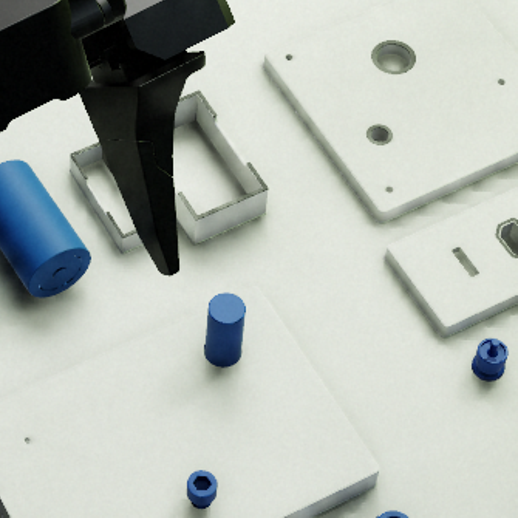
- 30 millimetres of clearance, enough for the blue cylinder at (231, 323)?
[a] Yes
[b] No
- a
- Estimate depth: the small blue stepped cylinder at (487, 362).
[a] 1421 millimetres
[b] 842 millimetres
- b
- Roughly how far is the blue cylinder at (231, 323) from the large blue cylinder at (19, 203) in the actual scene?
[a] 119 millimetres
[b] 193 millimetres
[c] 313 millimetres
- a
